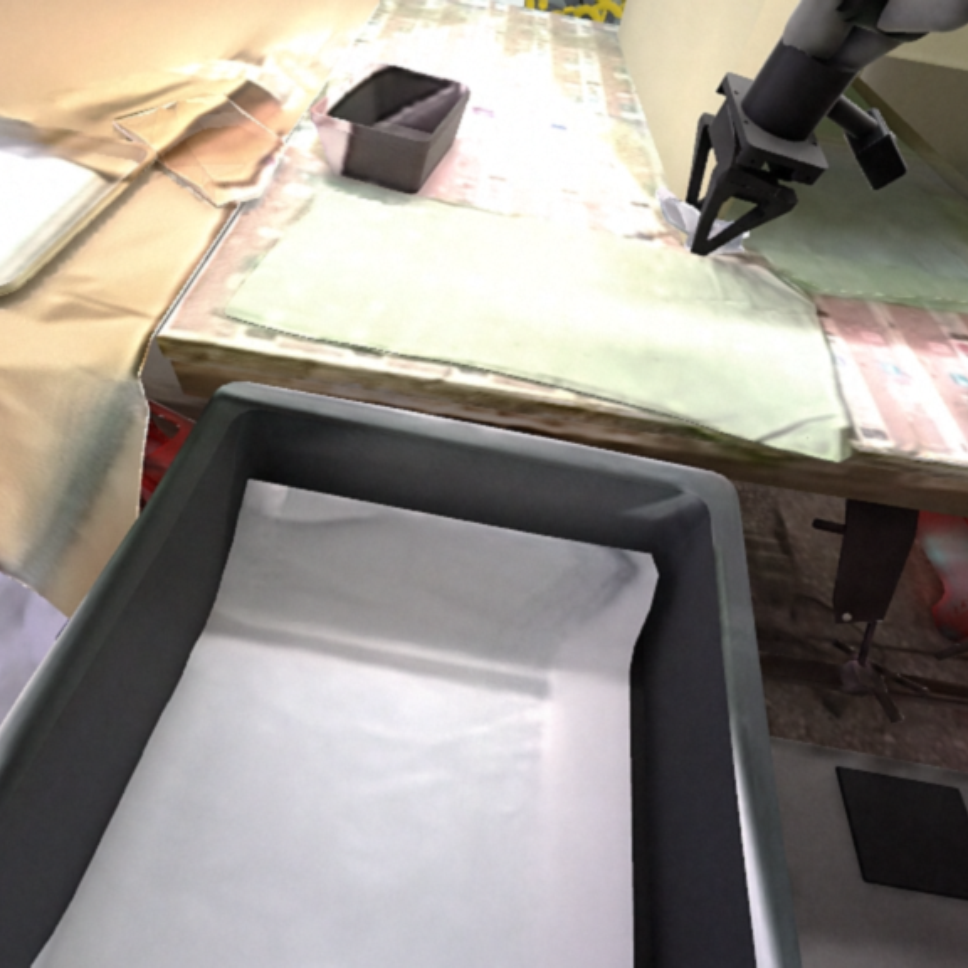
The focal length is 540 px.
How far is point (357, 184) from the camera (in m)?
0.67
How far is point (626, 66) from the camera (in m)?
1.06
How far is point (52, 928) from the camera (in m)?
0.23
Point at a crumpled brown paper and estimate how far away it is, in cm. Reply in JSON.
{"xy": [200, 135], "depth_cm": 61.1}
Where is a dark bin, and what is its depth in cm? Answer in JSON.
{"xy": [372, 105], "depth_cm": 74.7}
